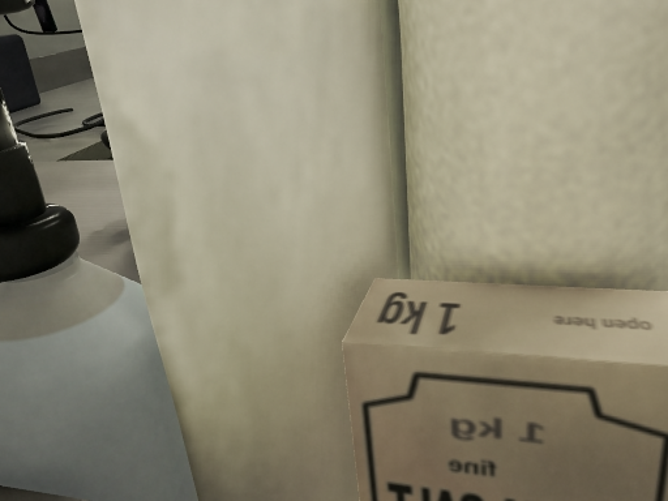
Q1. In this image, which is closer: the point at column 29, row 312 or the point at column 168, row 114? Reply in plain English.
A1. The point at column 168, row 114.

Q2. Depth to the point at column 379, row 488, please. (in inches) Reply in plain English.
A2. About 7.1 inches from the camera.

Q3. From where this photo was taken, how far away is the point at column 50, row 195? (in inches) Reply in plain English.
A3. About 36.2 inches.

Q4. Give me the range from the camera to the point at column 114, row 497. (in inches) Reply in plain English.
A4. Roughly 9.4 inches from the viewpoint.

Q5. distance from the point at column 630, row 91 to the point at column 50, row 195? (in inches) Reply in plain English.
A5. roughly 35.5 inches

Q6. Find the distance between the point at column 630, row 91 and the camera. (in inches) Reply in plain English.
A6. The point at column 630, row 91 sits about 6.2 inches away.

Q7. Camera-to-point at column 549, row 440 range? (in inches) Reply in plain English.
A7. Close to 6.2 inches.

